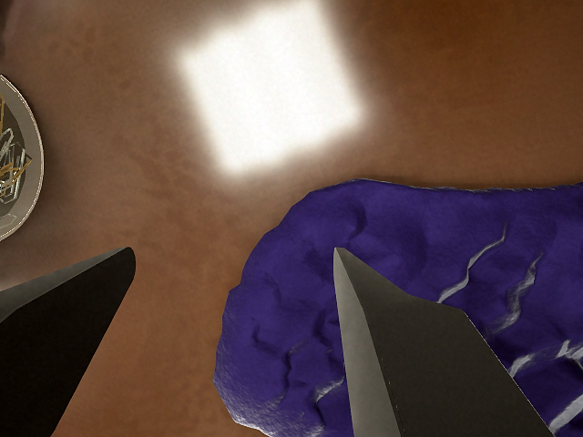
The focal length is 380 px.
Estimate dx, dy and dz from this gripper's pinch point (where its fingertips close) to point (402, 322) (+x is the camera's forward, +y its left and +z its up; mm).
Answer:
(-38, -25, -5)

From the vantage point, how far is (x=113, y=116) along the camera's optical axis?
0.172 meters

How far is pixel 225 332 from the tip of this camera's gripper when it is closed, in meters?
0.101

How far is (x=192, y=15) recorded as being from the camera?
0.522 ft

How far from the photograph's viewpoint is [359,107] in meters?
0.151

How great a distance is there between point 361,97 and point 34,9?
154 mm

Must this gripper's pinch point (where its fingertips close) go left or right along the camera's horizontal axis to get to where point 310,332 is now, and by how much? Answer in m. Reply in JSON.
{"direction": "right", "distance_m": 0.020}

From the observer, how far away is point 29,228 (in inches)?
7.37

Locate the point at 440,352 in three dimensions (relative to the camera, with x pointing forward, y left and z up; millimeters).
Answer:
(40, -15, -14)

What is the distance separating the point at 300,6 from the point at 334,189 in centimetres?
7.4

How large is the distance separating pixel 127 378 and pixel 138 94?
13.5cm

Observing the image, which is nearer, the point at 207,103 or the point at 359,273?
the point at 359,273

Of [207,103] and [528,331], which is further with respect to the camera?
[207,103]

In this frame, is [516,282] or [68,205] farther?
[68,205]

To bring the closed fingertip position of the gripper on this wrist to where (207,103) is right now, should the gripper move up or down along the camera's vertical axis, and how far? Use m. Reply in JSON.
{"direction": "up", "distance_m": 0.056}

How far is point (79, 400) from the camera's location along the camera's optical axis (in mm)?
194

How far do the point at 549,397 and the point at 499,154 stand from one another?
0.093 meters

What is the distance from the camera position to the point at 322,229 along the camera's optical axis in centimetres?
15.4

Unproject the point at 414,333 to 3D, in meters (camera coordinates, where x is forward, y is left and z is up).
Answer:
(0.043, -0.014, -0.013)

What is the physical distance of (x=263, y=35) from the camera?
0.155 m

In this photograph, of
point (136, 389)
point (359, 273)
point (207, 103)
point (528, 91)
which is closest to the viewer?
point (359, 273)

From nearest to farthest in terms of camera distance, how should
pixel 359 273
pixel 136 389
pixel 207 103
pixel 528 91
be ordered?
pixel 359 273
pixel 528 91
pixel 207 103
pixel 136 389

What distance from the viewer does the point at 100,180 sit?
0.177m

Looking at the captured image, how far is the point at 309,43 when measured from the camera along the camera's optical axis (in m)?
0.152

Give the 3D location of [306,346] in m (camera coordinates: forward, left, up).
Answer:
(0.161, -0.006, -0.054)

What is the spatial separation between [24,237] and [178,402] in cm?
11.2

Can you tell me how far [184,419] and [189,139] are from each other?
13.2 centimetres
